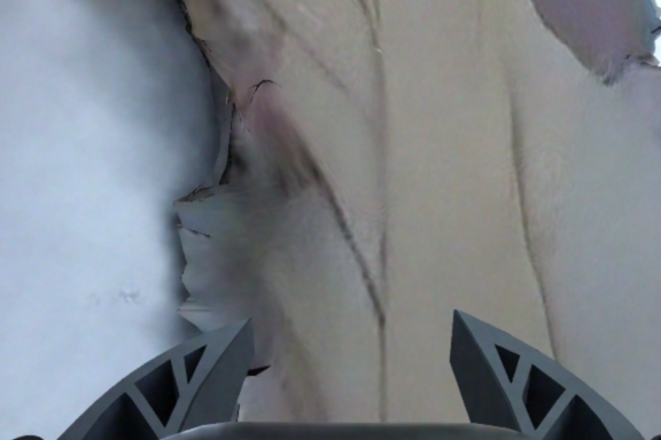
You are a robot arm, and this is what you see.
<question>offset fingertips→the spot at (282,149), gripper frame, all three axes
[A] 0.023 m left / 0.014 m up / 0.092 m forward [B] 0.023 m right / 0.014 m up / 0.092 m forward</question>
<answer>A</answer>
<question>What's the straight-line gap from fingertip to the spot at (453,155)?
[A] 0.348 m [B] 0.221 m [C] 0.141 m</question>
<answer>C</answer>
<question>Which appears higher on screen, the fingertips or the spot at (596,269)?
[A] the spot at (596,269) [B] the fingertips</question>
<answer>A</answer>
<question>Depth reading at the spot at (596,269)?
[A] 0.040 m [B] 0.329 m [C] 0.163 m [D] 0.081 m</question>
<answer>B</answer>
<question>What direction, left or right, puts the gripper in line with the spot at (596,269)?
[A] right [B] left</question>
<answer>A</answer>
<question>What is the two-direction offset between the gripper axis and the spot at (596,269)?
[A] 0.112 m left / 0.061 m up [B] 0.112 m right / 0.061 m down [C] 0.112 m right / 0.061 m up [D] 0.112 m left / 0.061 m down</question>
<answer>B</answer>
